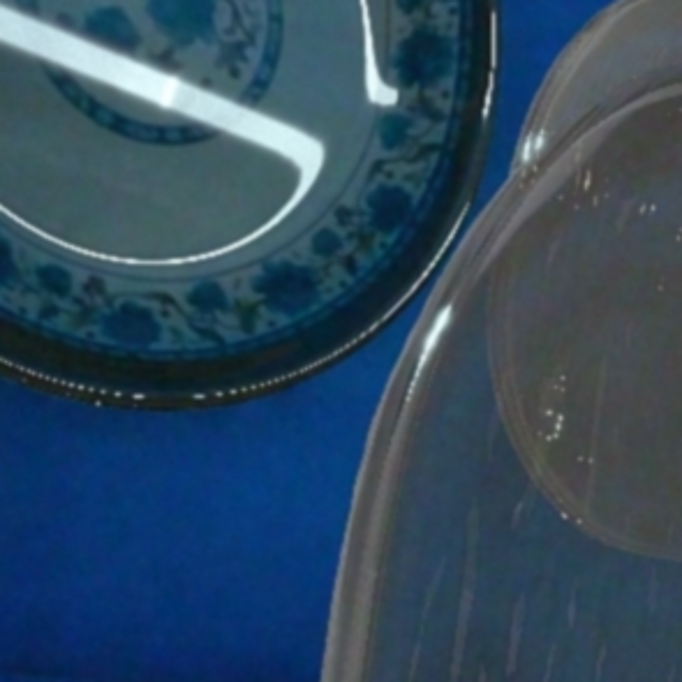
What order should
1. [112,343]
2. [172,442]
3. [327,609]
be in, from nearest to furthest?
[112,343] → [172,442] → [327,609]

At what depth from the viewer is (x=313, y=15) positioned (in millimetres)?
220

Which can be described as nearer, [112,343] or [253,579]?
[112,343]

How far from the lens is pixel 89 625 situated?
20.8 cm

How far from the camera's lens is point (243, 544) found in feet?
0.739

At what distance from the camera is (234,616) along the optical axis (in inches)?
8.84

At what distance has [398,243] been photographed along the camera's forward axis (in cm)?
22.0

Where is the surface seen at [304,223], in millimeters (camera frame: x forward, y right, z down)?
(218, -8, -24)

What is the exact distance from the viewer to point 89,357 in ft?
0.605

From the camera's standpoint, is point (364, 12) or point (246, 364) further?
point (364, 12)

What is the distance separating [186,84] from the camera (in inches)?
8.06

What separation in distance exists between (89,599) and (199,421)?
0.042 metres

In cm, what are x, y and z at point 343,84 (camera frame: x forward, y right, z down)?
(22.4, 0.0, -5.4)

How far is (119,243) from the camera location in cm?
19.8

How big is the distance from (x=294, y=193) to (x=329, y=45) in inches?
1.28

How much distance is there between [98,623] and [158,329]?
0.203 ft

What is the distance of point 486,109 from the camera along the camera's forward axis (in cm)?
22.5

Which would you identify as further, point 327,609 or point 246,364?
point 327,609

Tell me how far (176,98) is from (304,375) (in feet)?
0.194

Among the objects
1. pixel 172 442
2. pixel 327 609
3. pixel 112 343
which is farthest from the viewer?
pixel 327 609

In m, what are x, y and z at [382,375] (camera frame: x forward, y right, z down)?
(0.243, 0.010, 0.008)

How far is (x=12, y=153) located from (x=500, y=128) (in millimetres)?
122
